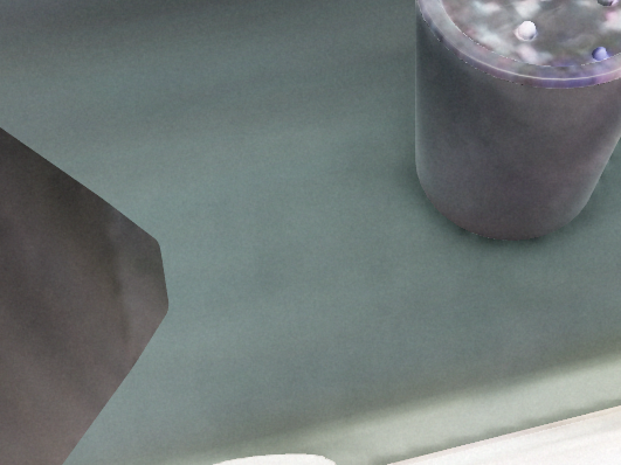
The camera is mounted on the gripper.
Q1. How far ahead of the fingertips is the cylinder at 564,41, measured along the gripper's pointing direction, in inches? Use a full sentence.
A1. The gripper's remaining advance to be level with the cylinder at 564,41 is 3.5in.

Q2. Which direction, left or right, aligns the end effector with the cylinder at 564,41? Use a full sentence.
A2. Horizontally, the cylinder at 564,41 is offset from the gripper to the right.

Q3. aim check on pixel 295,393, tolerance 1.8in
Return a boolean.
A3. False

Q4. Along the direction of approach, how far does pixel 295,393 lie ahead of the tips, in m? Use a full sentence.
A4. Along the gripper's pointing direction, pixel 295,393 lies ahead of the fingertips by 0.093m.

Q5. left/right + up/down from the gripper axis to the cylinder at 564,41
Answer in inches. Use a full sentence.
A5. The alignment correction needed for the cylinder at 564,41 in the gripper frame is 1.6in right and 0.8in up.

